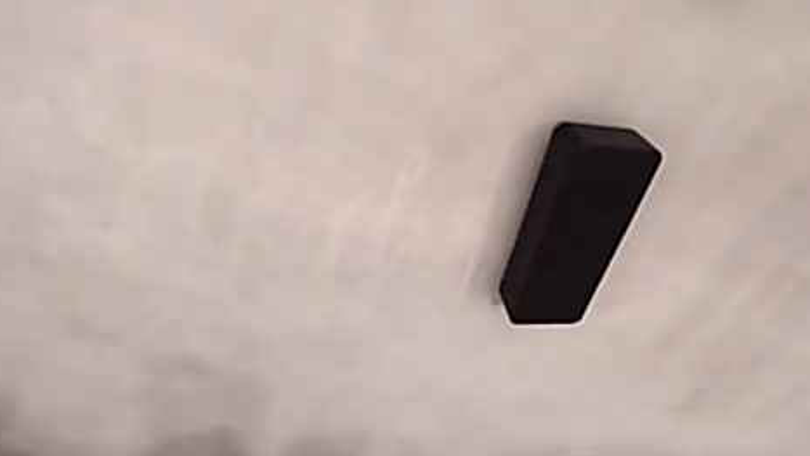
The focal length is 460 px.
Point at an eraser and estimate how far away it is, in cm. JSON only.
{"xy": [590, 219], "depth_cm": 24.3}
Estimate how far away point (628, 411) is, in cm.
43.5
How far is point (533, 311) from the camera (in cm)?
27.7
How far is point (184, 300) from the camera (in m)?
0.261
